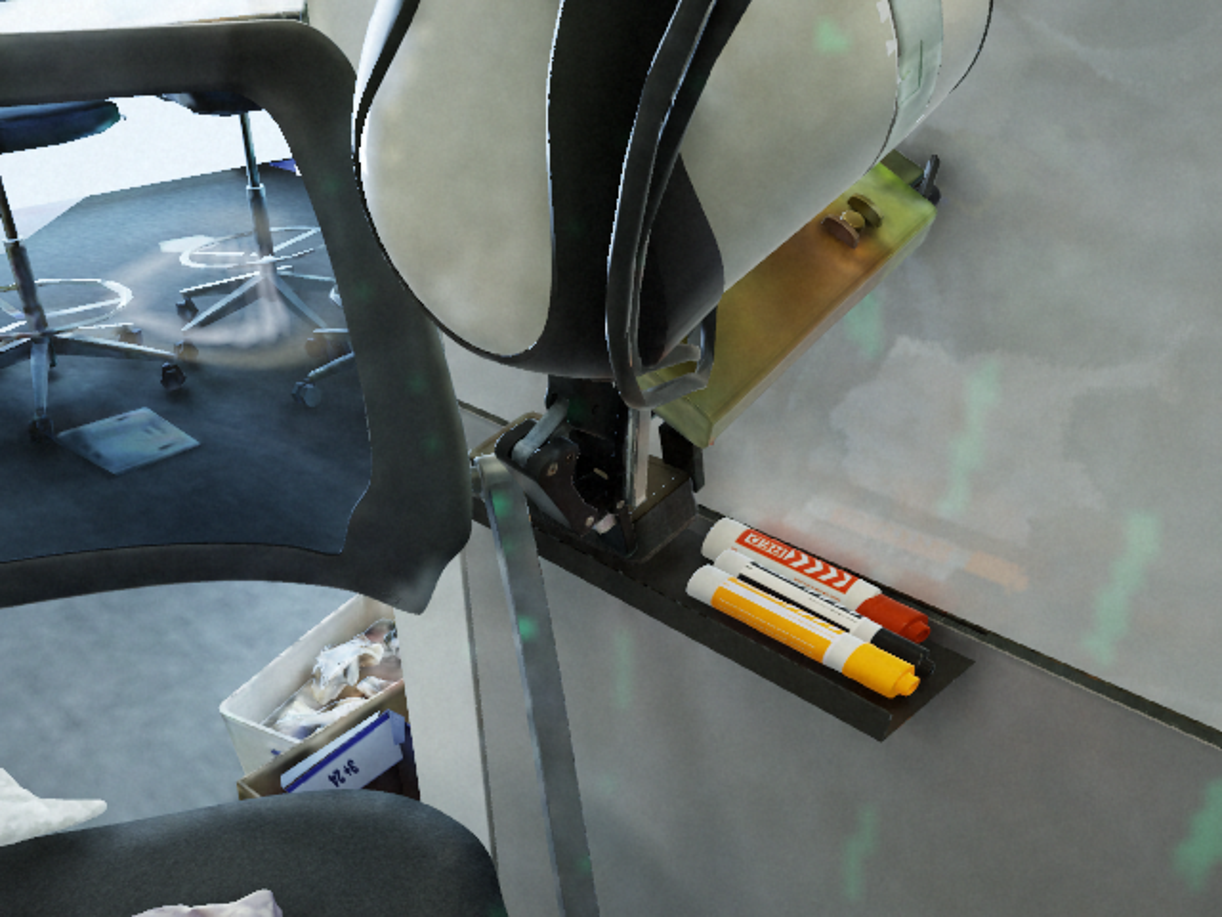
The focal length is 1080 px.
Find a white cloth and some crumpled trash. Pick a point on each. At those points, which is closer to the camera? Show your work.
White cloth: pixel (54, 816), depth ≈ 59.8 cm
Crumpled trash: pixel (344, 658), depth ≈ 171.3 cm
Compare the depths: 59.8 < 171.3
Answer: white cloth
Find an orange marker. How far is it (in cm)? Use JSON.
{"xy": [820, 633], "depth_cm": 48.6}
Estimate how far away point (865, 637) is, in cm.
48.8
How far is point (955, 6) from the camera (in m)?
0.270
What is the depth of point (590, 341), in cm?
23.8
